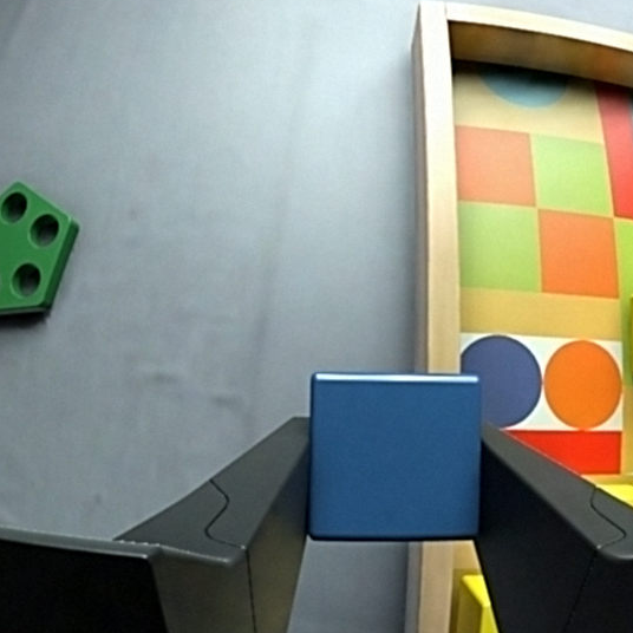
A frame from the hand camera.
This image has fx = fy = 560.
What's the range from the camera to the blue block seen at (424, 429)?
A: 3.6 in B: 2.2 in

A

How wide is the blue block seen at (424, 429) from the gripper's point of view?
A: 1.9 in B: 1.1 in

B

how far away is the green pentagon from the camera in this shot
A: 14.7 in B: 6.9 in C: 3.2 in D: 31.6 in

B

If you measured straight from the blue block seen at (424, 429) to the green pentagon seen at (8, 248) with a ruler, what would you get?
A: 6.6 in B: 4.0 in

A

